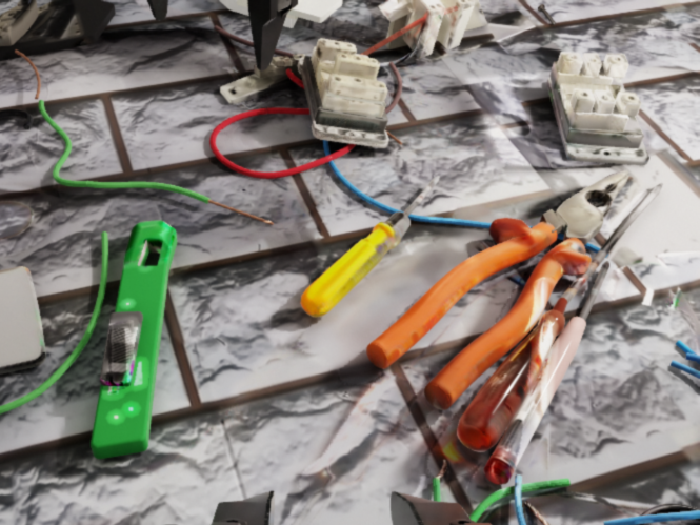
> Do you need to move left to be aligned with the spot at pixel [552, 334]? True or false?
false
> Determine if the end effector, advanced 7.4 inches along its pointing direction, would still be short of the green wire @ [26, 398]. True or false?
false
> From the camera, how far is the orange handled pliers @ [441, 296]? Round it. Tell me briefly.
The orange handled pliers @ [441, 296] sit 16 inches from the camera.
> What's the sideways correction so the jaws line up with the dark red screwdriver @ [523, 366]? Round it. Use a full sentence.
I need to move sideways to line up with the dark red screwdriver @ [523, 366], and the move is 4 inches to the right.
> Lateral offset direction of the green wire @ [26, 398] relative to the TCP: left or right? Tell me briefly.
Measured against the claw, the green wire @ [26, 398] lies left.
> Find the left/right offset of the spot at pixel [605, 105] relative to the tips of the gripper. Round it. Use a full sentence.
The left/right gap between the gripper fingers and the spot at pixel [605, 105] measures 7 inches to the right.
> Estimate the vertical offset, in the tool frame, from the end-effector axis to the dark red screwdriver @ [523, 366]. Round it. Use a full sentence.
Relative to where the jaws point in the wrist view, the dark red screwdriver @ [523, 366] is 1 inch up.
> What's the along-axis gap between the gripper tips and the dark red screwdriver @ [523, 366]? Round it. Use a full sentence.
In the gripper's forward direction, the gap from the tips to the dark red screwdriver @ [523, 366] measures 6 inches.
